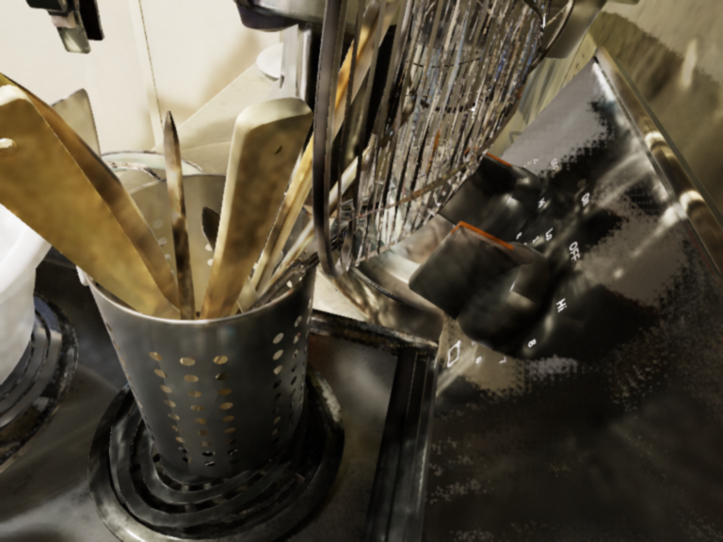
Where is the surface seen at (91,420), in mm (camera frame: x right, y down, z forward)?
(-215, 119, 352)

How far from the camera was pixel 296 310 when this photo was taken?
0.233m

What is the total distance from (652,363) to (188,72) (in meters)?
1.387

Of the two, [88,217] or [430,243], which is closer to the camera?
[88,217]

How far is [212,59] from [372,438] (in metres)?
1.173

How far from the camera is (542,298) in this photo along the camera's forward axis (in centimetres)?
17.6

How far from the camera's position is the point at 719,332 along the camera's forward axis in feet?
0.358

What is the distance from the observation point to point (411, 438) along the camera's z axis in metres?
0.379

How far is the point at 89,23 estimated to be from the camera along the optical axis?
452mm

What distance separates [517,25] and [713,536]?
5.90 inches

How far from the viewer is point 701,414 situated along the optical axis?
10.3 cm

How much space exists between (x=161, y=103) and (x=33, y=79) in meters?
0.613

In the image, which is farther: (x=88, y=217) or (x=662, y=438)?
(x=88, y=217)

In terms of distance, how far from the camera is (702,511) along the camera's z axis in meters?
0.093

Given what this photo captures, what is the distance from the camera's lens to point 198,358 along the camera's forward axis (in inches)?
8.42

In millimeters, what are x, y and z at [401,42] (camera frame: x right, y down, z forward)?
(19, -110, 214)

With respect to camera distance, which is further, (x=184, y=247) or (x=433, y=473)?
(x=184, y=247)
